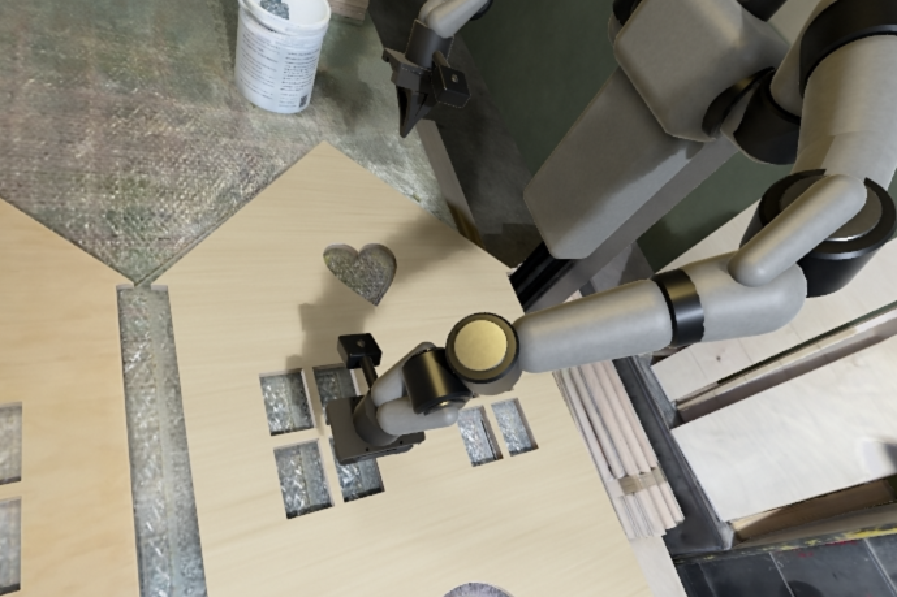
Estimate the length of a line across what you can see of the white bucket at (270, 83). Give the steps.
Real span ≈ 15.3 cm
Edge pixels: (237, 39), (322, 42)
Span in pixels = sqrt((322 - 237)^2 + (42 - 39)^2) = 85 px
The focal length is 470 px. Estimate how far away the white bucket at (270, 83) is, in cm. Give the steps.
Depth = focal length * real span / span in pixels = 470 * 15.3 / 85 = 84.6 cm
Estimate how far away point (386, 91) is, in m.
1.12
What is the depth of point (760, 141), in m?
0.55
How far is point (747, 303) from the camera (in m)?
0.35
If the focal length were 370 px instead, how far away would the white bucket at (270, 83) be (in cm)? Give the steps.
Depth = focal length * real span / span in pixels = 370 * 15.3 / 85 = 66.6 cm
